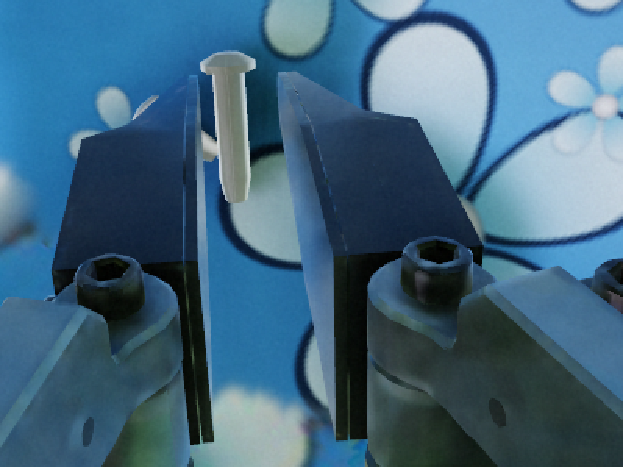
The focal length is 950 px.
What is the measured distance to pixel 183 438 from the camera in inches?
3.06

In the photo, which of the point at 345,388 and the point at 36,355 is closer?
the point at 36,355

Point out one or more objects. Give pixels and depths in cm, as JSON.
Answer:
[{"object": "metal fastener", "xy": [234, 144], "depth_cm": 14.5}]

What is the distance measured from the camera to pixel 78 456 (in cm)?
6.0

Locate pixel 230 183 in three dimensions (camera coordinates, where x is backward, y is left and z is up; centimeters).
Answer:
(-14.8, 1.3, 0.8)

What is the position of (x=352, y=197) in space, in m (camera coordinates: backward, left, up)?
(-0.089, -0.004, 0.003)

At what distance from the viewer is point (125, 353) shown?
67 millimetres

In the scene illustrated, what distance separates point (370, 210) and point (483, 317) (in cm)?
2.6

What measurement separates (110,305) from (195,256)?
0.040ft

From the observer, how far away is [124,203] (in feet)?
0.288

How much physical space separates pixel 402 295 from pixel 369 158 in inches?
1.01

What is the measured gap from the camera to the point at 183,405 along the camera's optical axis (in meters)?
0.077

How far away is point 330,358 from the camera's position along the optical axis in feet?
0.295

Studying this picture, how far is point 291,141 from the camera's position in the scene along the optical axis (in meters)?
0.117

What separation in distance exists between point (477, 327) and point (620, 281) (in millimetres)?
14

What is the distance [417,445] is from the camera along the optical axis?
0.251 feet
